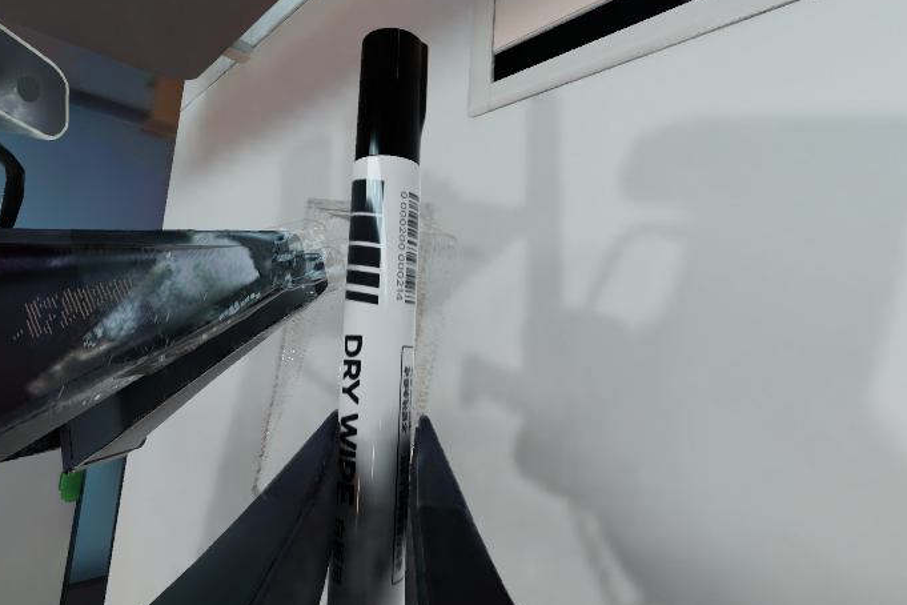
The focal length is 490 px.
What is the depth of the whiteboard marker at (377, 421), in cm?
10.1
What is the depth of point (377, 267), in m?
0.100
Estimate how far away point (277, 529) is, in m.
0.071
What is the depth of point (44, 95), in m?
0.151
